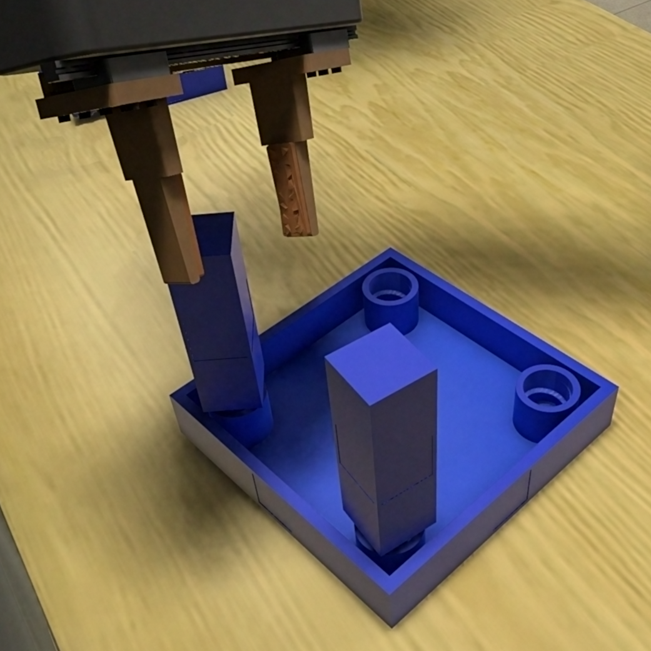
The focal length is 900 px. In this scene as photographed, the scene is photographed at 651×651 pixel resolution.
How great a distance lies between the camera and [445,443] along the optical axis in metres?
0.457

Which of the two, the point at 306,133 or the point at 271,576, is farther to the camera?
the point at 271,576

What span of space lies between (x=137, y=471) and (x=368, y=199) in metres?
0.254

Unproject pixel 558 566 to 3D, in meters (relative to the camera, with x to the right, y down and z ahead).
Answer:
(0.106, 0.110, 0.407)

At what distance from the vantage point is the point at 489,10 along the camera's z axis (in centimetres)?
80.0

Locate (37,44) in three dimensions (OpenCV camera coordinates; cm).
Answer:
(-7.8, -7.6, 24.9)

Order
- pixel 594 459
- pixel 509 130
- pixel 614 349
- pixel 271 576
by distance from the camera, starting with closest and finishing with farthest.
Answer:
pixel 271 576 → pixel 594 459 → pixel 614 349 → pixel 509 130

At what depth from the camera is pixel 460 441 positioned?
45.7 cm

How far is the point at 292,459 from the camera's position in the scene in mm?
457

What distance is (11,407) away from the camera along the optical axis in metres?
0.507

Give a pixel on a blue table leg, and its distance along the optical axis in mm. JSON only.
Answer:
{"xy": [392, 488], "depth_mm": 352}

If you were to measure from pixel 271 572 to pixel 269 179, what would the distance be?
1.032ft

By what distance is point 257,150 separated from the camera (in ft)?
2.203

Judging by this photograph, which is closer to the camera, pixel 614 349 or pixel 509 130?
pixel 614 349

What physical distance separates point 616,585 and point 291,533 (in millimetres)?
152

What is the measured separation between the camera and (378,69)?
2.436 feet

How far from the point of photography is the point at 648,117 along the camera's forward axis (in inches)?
26.01

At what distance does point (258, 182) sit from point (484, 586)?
345 mm
